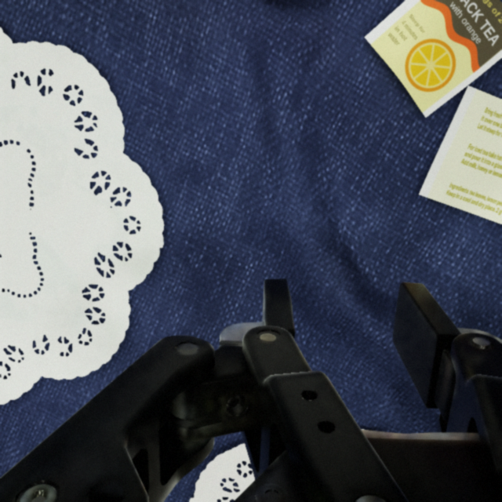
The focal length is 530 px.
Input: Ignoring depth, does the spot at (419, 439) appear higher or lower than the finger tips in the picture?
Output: Lower.
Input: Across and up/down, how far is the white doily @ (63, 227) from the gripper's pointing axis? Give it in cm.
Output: left 14.7, then down 2.2
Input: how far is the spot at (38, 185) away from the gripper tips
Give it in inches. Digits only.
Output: 9.1
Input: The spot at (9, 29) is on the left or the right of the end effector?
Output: left
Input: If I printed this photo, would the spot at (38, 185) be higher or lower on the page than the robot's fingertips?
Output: Higher.
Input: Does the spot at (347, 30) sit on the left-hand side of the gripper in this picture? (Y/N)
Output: N.
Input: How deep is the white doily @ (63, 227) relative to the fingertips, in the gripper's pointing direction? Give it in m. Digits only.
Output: 0.162
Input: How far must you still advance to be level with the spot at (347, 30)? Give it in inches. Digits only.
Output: 6.3
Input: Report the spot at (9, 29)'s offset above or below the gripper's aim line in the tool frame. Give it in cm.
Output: up 9.4
